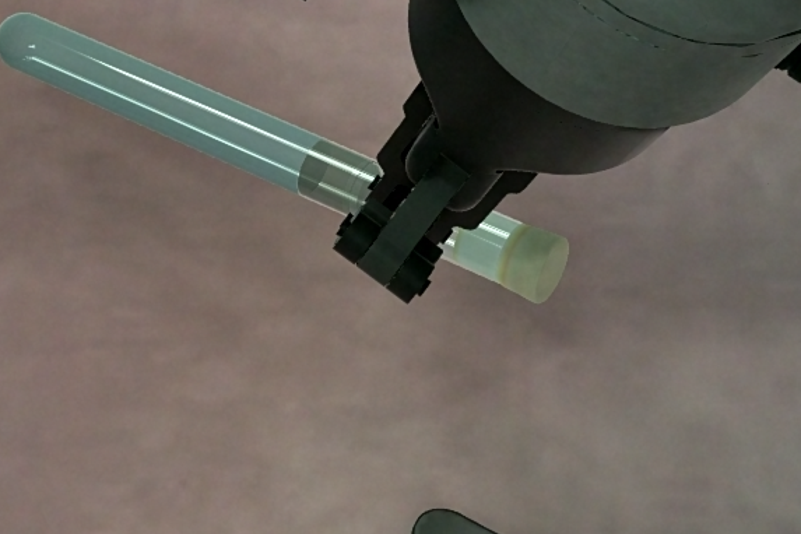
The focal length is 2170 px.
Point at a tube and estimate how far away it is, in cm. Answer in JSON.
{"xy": [200, 112], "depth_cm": 67.7}
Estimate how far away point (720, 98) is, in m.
0.486
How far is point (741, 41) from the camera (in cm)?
45.2
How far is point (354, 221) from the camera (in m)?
0.552
